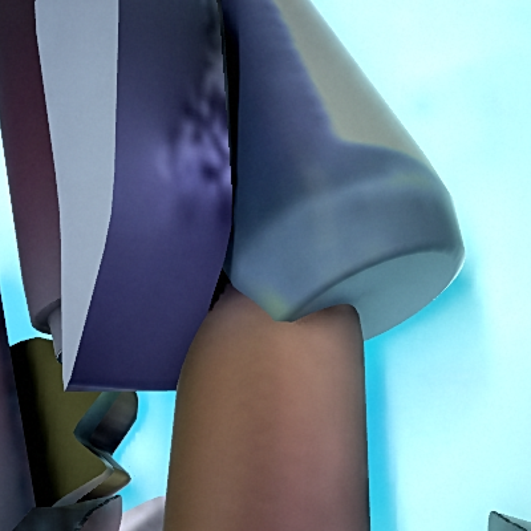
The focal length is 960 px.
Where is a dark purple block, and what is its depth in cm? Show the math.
Location: (125, 100)
Opposite edges: (58, 199), (233, 186)
Size in the image = sqrt((233 - 58)^2 + (199 - 186)^2) = 175 px
Physical size: about 4.2 cm
Distance from the camera = focal length * physical size / size in the image = 960 * 4.2 / 175 = 23.0 cm
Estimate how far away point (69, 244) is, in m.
0.224
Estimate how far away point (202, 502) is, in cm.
20.8
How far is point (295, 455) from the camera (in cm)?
20.9
